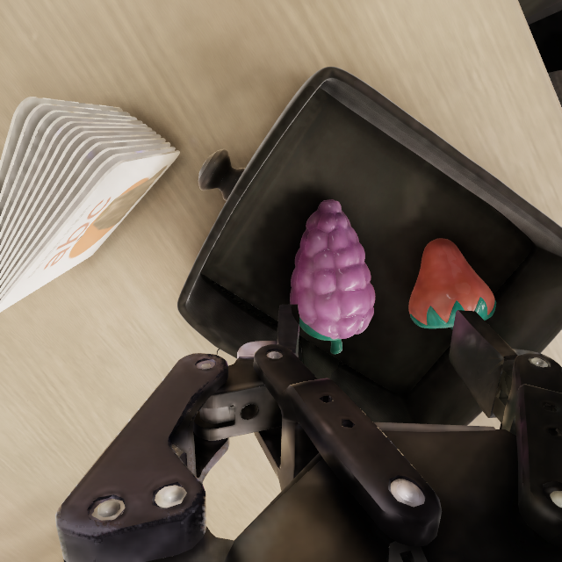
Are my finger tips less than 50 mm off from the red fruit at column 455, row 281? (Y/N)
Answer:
N
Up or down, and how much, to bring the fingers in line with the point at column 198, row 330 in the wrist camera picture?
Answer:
down by 21 mm
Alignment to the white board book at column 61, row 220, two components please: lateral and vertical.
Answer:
left by 121 mm and up by 40 mm
